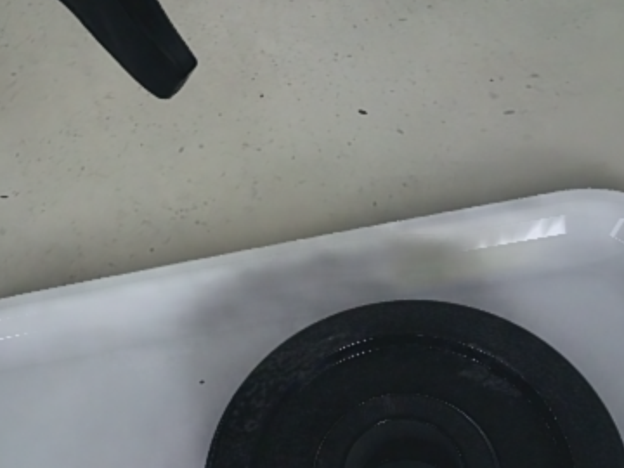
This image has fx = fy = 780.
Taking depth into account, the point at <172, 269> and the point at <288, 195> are 2.1in apart.
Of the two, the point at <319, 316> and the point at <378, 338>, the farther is the point at <319, 316>.
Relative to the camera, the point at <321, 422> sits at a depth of 7.2in.
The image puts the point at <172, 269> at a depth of 9.5in.
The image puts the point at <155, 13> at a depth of 7.0in.
